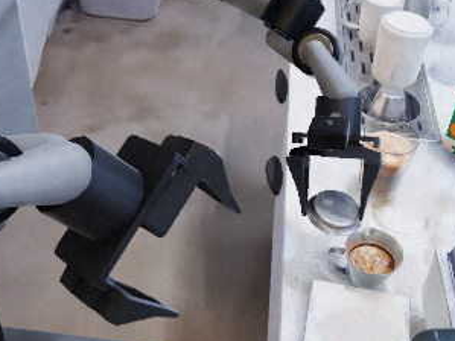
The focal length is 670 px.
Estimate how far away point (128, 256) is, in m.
1.94
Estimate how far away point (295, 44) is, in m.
0.81
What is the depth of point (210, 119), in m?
2.46
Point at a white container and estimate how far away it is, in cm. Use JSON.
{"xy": [372, 17], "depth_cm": 125.9}
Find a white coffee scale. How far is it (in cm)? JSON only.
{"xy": [373, 329], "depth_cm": 77.7}
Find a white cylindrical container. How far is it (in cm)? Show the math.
Position in the image: (413, 34)
Endpoints: (376, 45), (425, 53)
Size in pixels = sqrt((425 - 376)^2 + (53 - 45)^2) = 50 px
Physical size: about 8.5 cm
Depth = focal length * physical size / size in pixels = 670 * 8.5 / 50 = 113.9 cm
